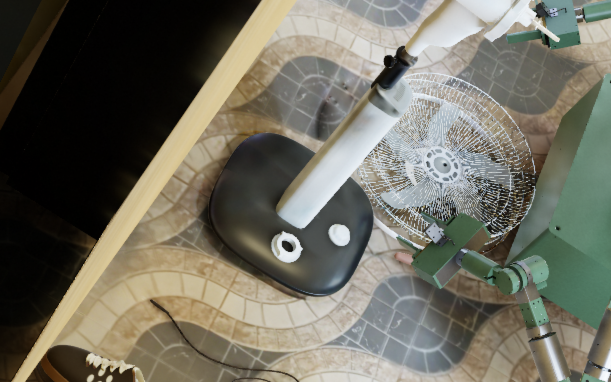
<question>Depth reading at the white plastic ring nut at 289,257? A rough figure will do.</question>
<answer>11 ft.</answer>
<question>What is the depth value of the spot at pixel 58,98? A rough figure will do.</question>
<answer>10 ft.</answer>
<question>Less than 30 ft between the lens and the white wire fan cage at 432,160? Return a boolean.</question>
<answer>True</answer>
